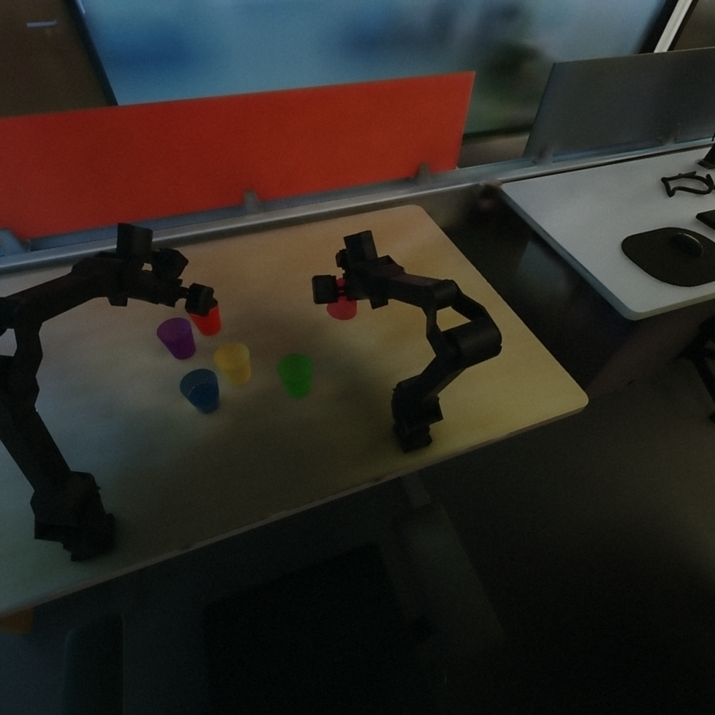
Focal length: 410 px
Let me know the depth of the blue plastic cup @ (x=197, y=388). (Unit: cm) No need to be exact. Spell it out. Eighty-nine centimetres.
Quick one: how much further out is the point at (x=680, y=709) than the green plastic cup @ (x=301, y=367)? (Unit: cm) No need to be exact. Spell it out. Twenty-three centimetres.
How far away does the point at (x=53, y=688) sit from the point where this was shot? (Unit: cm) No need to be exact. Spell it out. One hundred sixteen centimetres.
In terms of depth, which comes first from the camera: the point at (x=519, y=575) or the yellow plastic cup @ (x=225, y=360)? The yellow plastic cup @ (x=225, y=360).
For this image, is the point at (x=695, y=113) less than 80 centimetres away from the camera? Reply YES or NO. NO.
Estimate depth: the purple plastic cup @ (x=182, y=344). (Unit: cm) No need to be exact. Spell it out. Ninety-five centimetres.
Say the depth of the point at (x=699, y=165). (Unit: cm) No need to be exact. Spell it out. One hundred sixty-six centimetres.
